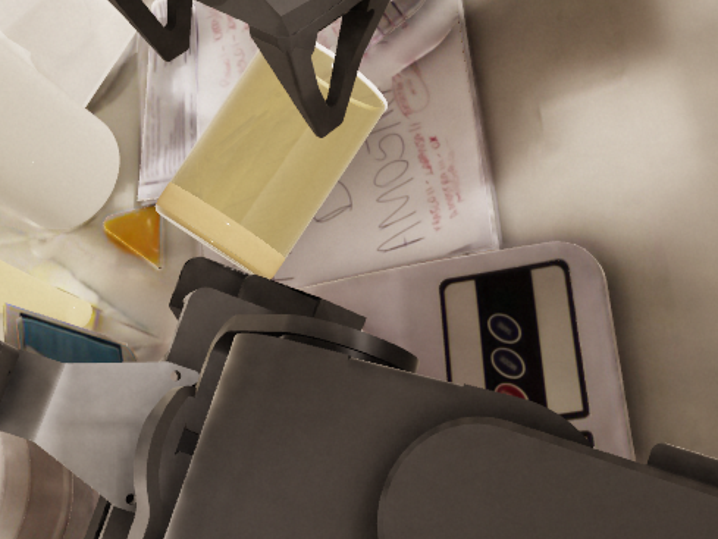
**Question:** What distance is point (282, 59) from the camera at? Round it. Use a full sentence.
**Answer:** The camera's distance to point (282, 59) comes out to 42 cm.

**Question:** What depth does the camera see point (576, 360) at? Round it. Use a full sentence.
**Answer:** Looking through the camera, point (576, 360) is about 47 cm away.

**Question:** distance from camera to point (151, 109)? Round it. Use a full sentence.
**Answer:** As far as I can tell, point (151, 109) is 62 cm from the camera.

**Question:** Along the camera's viewing axis, how much farther is point (483, 176) than point (313, 304)? Round it. Use a full sentence.
**Answer:** The depth of point (483, 176) exceeds that of point (313, 304) by 12 cm.

**Question:** Is the gap between the camera and point (499, 35) smaller than 90 cm? Answer yes or no.
**Answer:** Yes

**Question:** From where this photo was taken, how far away is point (504, 320)? Round it. Use a full sentence.
**Answer:** Relative to the camera, point (504, 320) sits at a depth of 48 cm.

**Question:** I'd like to know the distance between point (151, 109) and point (576, 360). Round it. Use a full sentence.
**Answer:** Taking depth into account, point (151, 109) and point (576, 360) are 28 cm apart.

